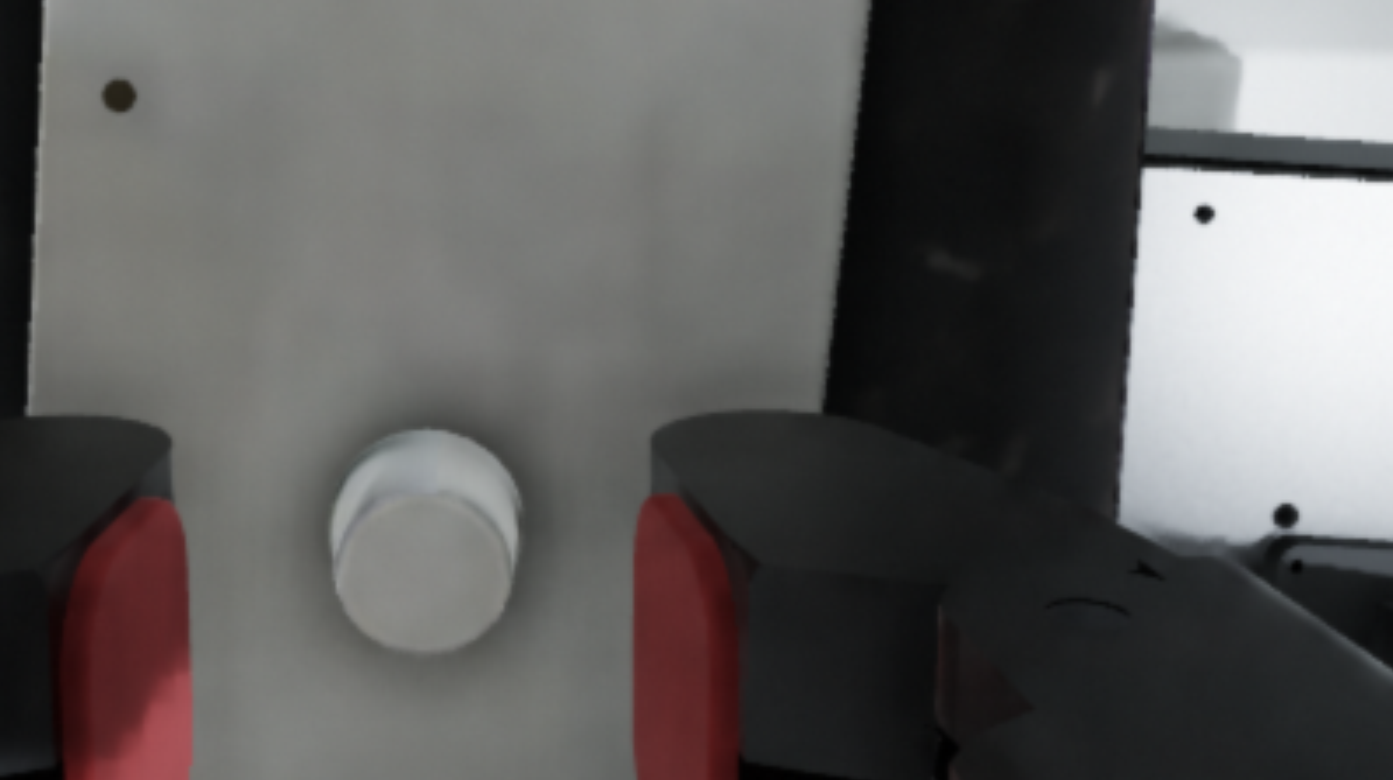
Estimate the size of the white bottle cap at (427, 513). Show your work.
True span ≈ 2.7 cm
Opposite edges: (427, 431), (427, 654)
Span in pixels = 654 - 431 = 223 px
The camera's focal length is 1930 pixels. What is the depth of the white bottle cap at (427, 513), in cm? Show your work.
Depth = focal length * true span / span in pixels = 1930 * 2.7 / 223 = 23.4 cm
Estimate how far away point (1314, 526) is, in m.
0.920
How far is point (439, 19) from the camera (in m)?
0.231
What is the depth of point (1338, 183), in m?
0.891
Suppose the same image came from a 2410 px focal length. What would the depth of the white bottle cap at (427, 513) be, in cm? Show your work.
Depth = focal length * true span / span in pixels = 2410 * 2.7 / 223 = 29.2 cm
